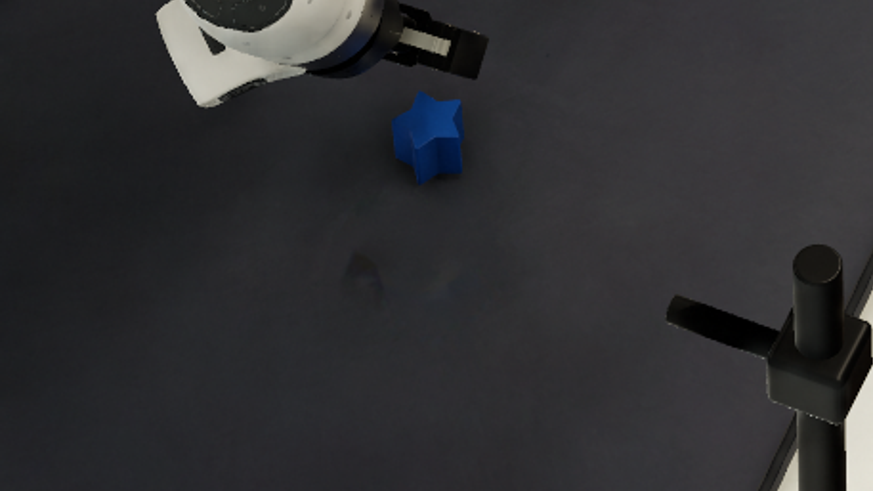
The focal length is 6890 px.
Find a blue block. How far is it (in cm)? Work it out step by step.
Location: (428, 155)
Edges: (425, 93), (432, 177)
Size in pixels = sqrt((432 - 425)**2 + (177 - 93)**2) = 84 px
Physical size ~ 5.2 cm
Depth = focal length * physical size / size in pixels = 6890 * 5.2 / 84 = 426.5 cm
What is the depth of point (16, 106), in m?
4.23
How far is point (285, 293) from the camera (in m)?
4.15
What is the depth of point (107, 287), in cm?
414.8
